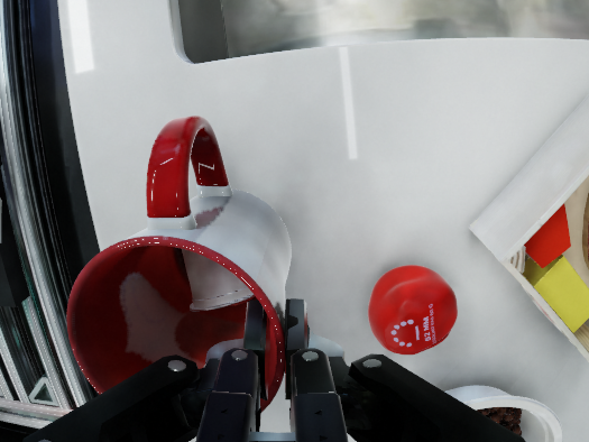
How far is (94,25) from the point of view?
0.27 meters

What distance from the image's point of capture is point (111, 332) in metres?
0.19

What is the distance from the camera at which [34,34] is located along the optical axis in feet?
1.00

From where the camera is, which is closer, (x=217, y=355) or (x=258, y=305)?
(x=217, y=355)

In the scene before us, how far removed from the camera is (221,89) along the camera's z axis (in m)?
0.28

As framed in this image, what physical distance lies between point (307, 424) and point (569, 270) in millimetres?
243

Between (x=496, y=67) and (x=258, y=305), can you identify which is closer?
(x=258, y=305)

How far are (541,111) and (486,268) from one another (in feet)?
0.38

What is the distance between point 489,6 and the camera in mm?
395

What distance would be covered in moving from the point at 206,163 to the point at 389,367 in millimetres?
144

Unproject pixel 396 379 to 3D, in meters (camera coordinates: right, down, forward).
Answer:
(0.030, 0.046, 0.121)

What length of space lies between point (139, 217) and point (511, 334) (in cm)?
29.4

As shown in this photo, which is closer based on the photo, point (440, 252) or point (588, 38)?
point (440, 252)

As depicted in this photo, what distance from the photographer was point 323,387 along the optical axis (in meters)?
0.12

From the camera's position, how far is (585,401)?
1.092 feet

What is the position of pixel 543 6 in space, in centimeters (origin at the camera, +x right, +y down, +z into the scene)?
(26.6, -22.8, 38.9)

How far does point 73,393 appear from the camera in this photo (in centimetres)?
36.4
